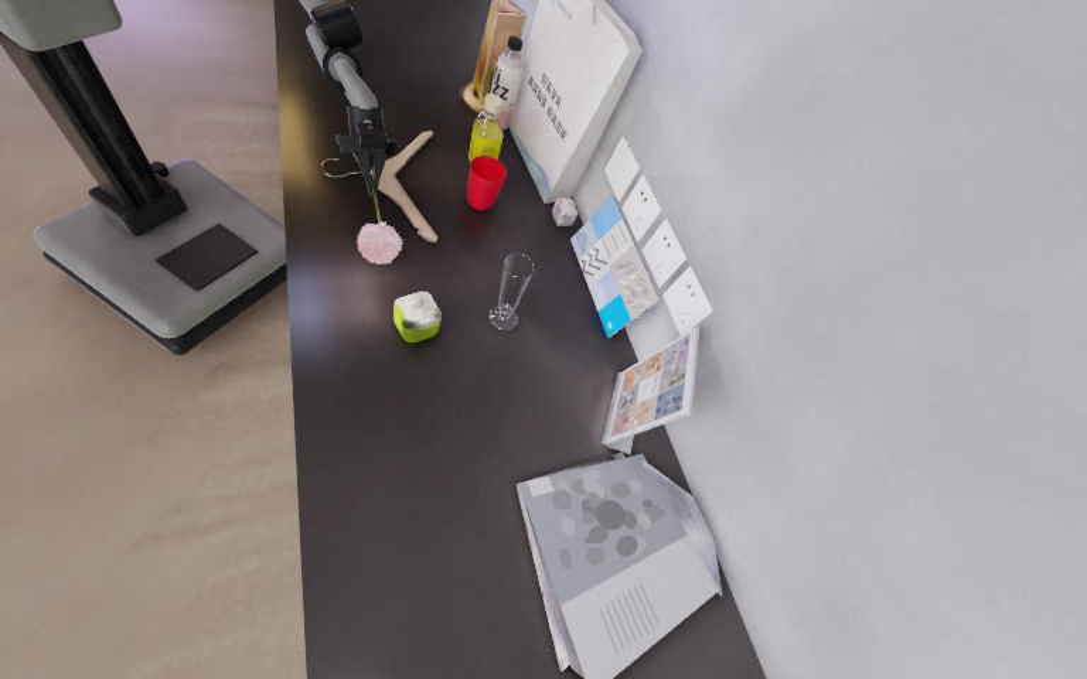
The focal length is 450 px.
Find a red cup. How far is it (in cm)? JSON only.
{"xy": [481, 195], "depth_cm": 90.2}
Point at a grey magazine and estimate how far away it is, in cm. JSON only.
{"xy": [651, 565], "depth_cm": 68.5}
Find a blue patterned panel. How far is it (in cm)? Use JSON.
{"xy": [616, 280], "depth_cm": 87.9}
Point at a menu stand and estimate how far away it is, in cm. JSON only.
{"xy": [668, 385], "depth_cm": 67.8}
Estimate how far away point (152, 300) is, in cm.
119.1
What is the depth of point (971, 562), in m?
0.426
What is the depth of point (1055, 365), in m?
0.361
